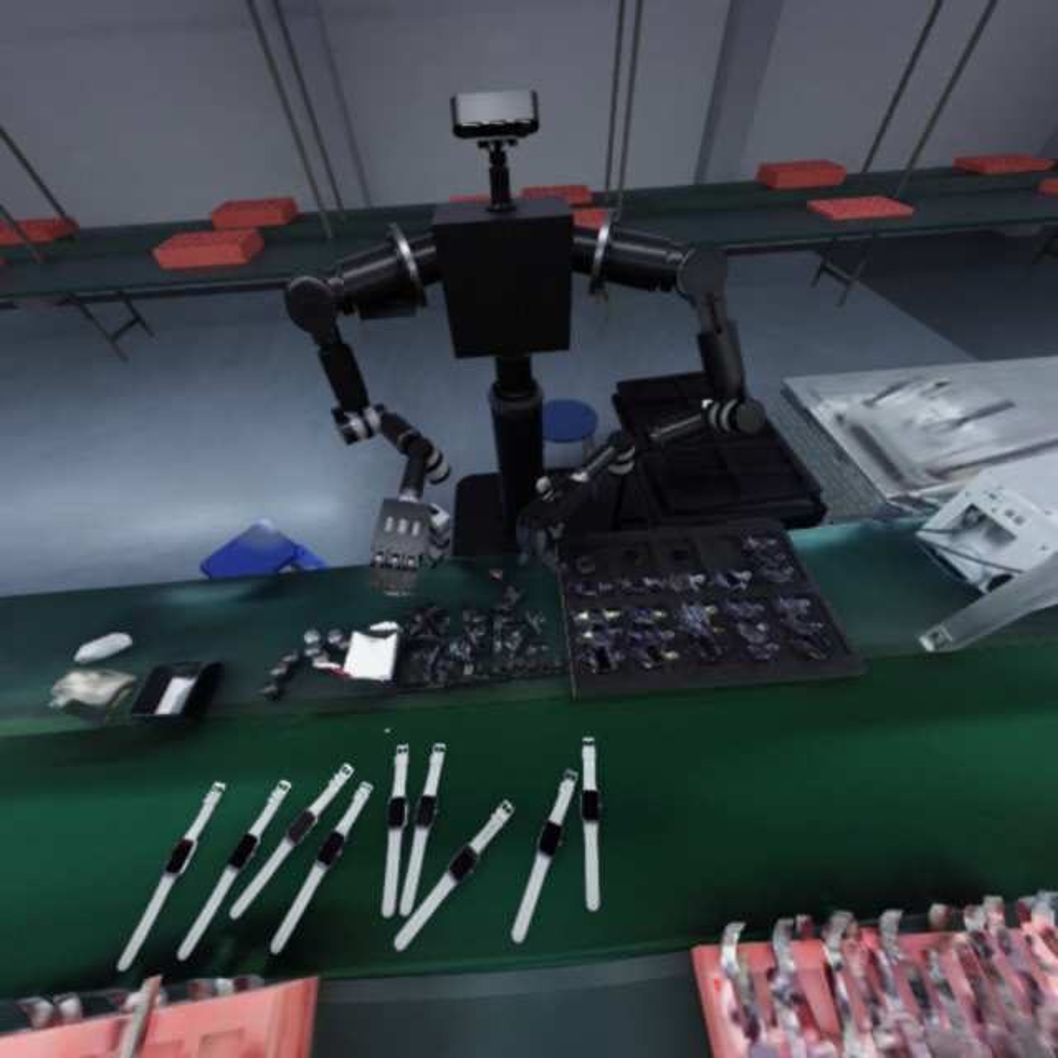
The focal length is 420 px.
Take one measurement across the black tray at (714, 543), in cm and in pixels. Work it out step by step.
Real size ≈ 59.9 cm
Opposite edges: (564, 616), (824, 596)
Apparent size = √((824 − 564)² + (616 − 596)²) = 261 px
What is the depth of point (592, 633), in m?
0.89
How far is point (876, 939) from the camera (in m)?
0.57
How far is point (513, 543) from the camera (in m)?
1.58
